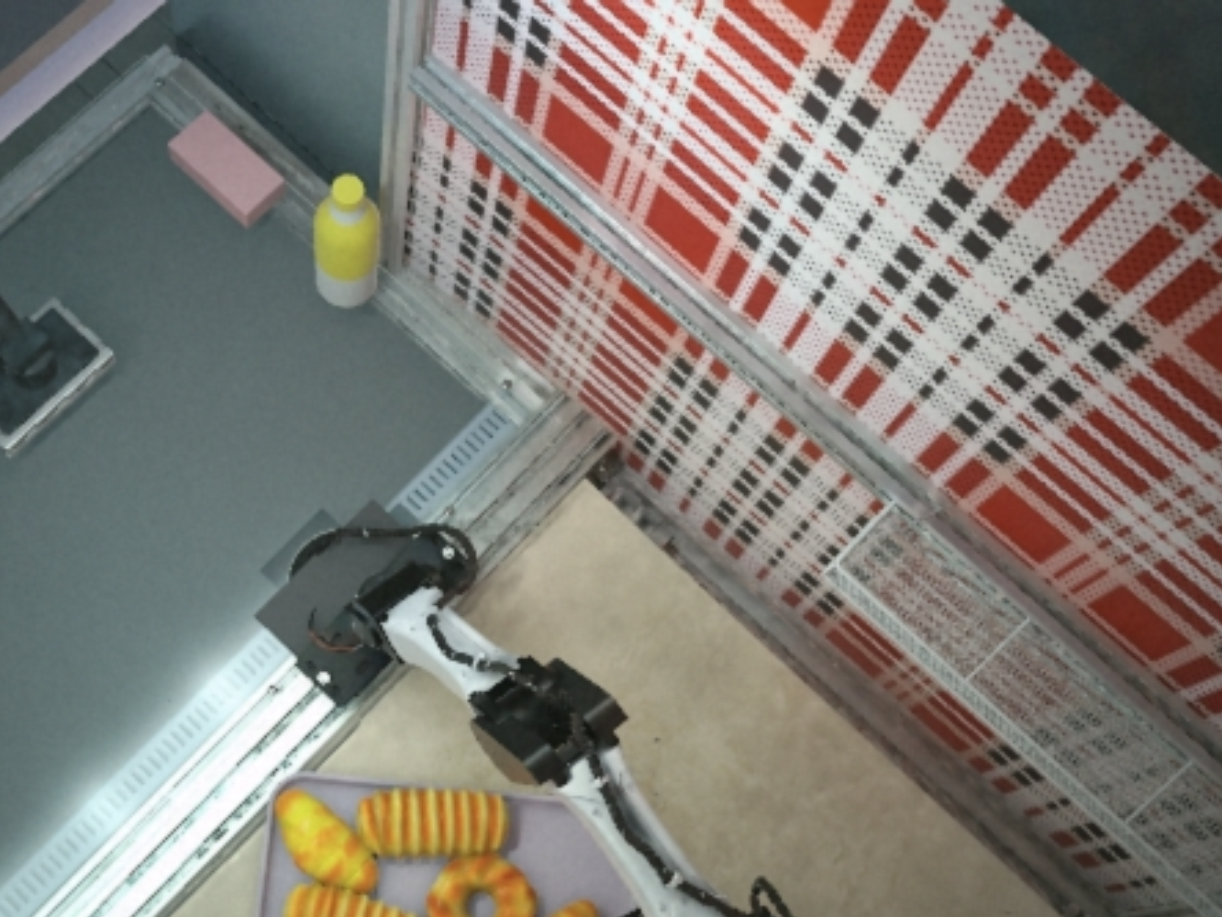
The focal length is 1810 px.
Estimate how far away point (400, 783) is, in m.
1.792
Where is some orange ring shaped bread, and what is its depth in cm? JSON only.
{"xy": [502, 890], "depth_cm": 176.1}
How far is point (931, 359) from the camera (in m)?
1.341
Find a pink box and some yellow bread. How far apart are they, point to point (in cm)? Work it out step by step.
Pink box: at (232, 172), depth ≈ 194.8 cm
Yellow bread: at (315, 821), depth ≈ 175.4 cm
Difference in the image plane ≈ 67.2 cm
Depth difference = 194.8 − 175.4 = 19.4 cm
Distance = √(difference in the image plane² + depth difference²) = √(67.2² + 19.4²) = 69.9 cm
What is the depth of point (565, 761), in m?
1.425
